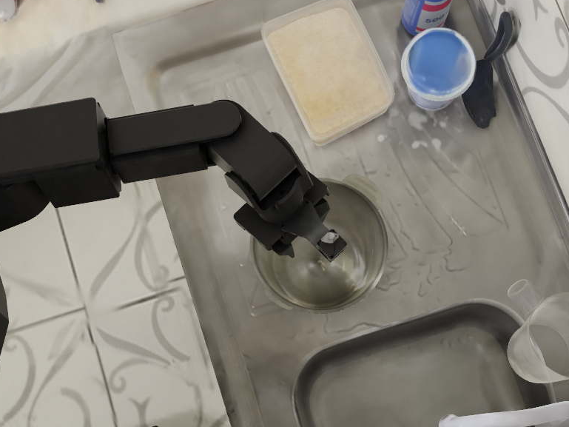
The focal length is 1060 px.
Need to know if point <52, 118> is further from the camera than the blue detergent bottle near <422, 15>.

Nope

Answer this for the image: point <172, 171> closer to the camera than point <342, 193>?

Yep

Depth reading at the sink basin near <502, 317>? Tell me briefly.

That's 1.57m.

